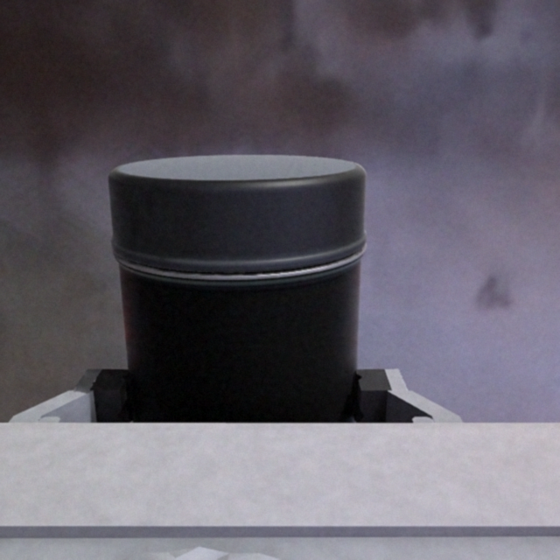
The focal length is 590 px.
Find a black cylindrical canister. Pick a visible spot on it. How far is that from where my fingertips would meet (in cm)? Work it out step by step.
Where the fingertips would meet: at (244, 385), depth ≈ 20.2 cm
Black cylindrical canister: at (295, 212), depth ≈ 15.7 cm
Ahead = object depth - fingertip depth = 15.7 - 20.2 = -4.5 cm
Right of the fingertips ≈ 1.6 cm
Down from the fingertips ≈ -5.4 cm
Total distance = √(ahead² + right² + down²) = √((-4.5)² + 1.6² + (-5.4)²) = 7.2 cm
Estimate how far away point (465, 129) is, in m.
0.375
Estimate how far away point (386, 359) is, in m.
0.425
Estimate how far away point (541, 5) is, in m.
0.357
